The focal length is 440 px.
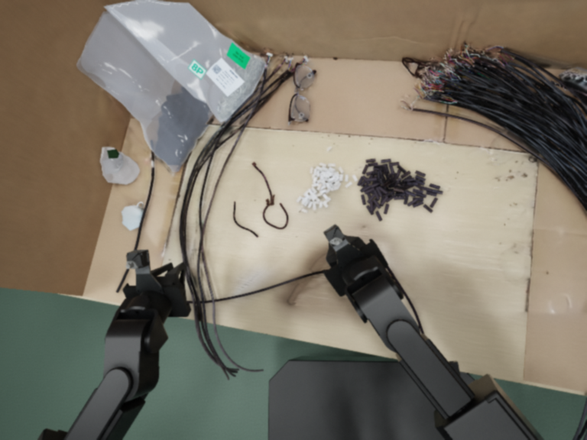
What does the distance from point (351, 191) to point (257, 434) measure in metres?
1.05

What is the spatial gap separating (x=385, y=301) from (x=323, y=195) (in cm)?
31.2

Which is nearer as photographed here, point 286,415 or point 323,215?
point 323,215

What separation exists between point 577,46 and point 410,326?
601 millimetres

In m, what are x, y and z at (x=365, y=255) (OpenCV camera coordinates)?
(0.122, 0.060, 0.746)

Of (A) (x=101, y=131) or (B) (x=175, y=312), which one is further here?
(A) (x=101, y=131)

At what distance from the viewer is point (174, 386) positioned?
5.364ft

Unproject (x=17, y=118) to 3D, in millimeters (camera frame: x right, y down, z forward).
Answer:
(-472, -173, 754)

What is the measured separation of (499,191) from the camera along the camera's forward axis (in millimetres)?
843

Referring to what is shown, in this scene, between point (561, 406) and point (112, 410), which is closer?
point (112, 410)

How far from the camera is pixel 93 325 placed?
1.76 m

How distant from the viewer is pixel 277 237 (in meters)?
0.91

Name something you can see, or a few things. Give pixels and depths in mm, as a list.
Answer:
- small whitish container (119, 169): 969 mm
- eyeglasses (303, 75): 956 mm

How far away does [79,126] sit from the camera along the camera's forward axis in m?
0.90

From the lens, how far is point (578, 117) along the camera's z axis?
80.8cm

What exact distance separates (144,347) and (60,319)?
4.546ft

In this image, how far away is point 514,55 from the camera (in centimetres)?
83.1

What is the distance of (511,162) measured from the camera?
0.85 metres
